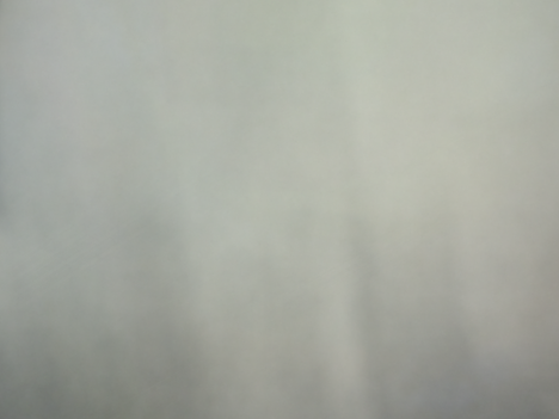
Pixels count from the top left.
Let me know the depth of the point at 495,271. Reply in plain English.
The point at 495,271 has a depth from the camera of 0.137 m.
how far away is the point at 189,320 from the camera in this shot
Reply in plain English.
From the viewpoint of this photo, the point at 189,320 is 0.164 m away.
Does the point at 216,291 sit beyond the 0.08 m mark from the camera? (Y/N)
Y
